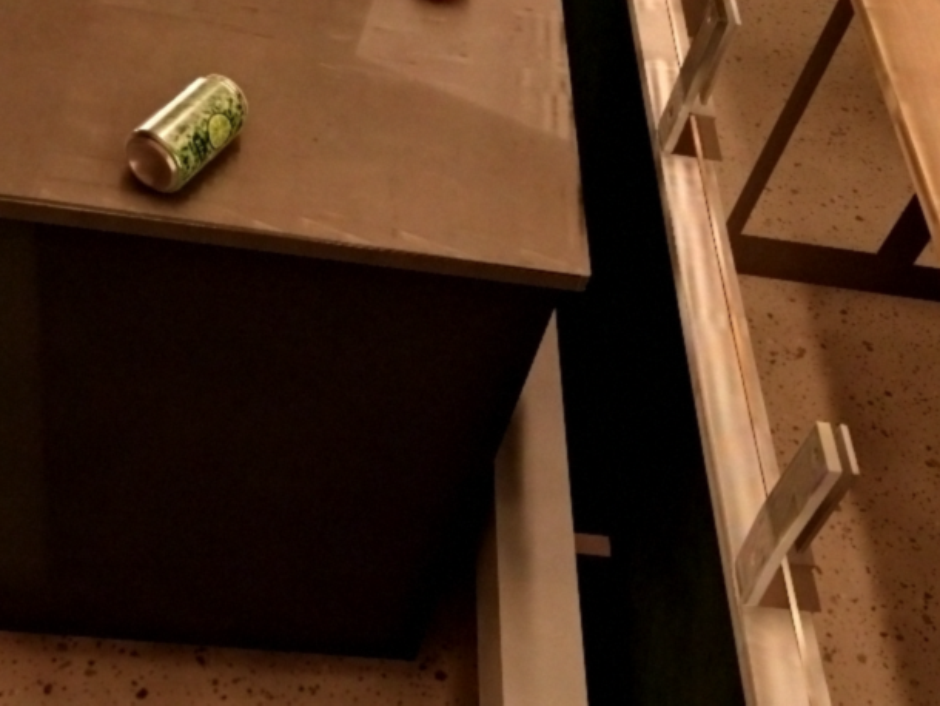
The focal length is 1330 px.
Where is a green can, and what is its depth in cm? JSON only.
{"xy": [218, 114], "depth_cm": 121.9}
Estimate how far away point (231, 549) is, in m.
1.63
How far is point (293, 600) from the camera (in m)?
1.72
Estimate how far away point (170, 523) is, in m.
1.58
